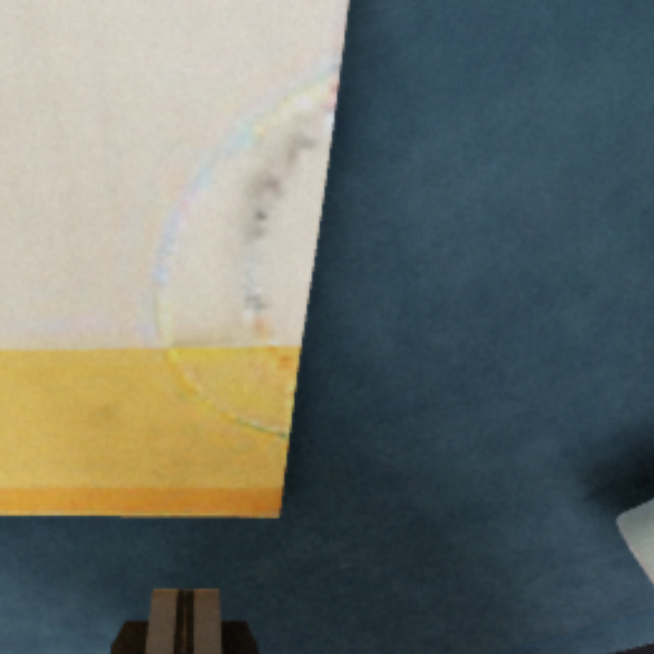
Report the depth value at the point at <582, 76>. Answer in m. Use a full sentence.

Measured from the camera, the point at <582, 76> is 0.087 m away.

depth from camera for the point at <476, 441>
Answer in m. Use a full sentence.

The depth of the point at <476, 441> is 0.130 m.

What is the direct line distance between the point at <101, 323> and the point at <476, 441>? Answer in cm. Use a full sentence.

The segment joining the point at <101, 323> and the point at <476, 441> has a length of 8.6 cm.

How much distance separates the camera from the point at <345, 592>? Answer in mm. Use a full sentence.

From where the picture was taken, the point at <345, 592> is about 159 mm away.

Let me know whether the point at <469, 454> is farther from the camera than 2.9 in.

Yes

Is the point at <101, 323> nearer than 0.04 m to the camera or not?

No

